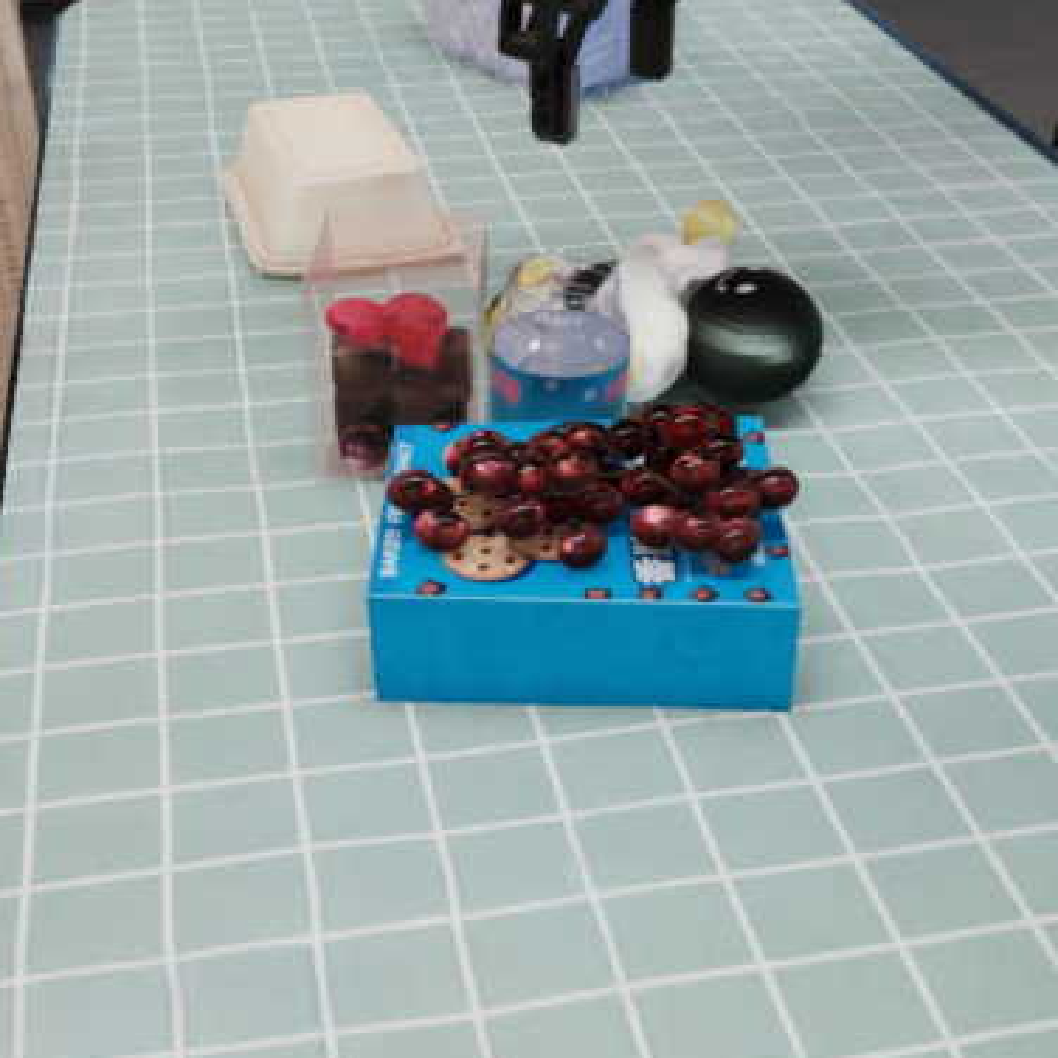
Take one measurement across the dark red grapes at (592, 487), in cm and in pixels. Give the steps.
Real size ≈ 16.1 cm
Edges: (386, 495), (798, 480)
Size in the image = √((798 − 386)² + (495 − 480)²) = 412 px
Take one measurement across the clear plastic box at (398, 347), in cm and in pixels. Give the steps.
Real size ≈ 8.5 cm
Edges: (303, 347), (486, 347)
Size in the image = 486 − 303 = 183 px
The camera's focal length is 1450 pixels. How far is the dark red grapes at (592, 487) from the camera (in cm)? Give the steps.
Depth = focal length × real size / size in the image = 1450 × 16.1 / 412 = 56.7 cm
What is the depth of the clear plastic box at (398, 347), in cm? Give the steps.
Depth = focal length × real size / size in the image = 1450 × 8.5 / 183 = 67.3 cm
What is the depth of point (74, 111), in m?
1.09
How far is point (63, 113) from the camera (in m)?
1.08
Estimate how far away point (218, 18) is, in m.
1.27
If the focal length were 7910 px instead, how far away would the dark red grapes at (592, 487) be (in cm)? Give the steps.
Depth = focal length × real size / size in the image = 7910 × 16.1 / 412 = 309.1 cm
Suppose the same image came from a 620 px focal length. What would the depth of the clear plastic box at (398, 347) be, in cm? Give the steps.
Depth = focal length × real size / size in the image = 620 × 8.5 / 183 = 28.8 cm
